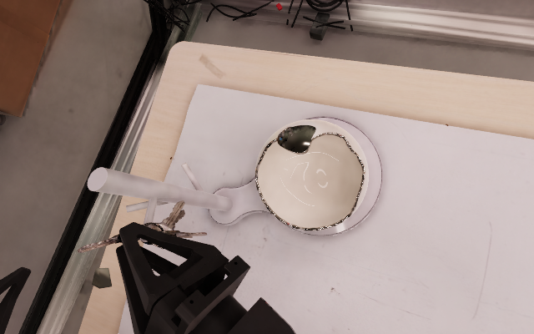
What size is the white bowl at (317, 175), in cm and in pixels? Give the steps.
True span ≈ 13.8 cm
Opposite edges: (255, 175), (368, 175)
Span in pixels = 368 - 255 = 113 px
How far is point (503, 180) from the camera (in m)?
0.407
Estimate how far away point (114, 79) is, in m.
1.395
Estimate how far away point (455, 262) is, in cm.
40.5
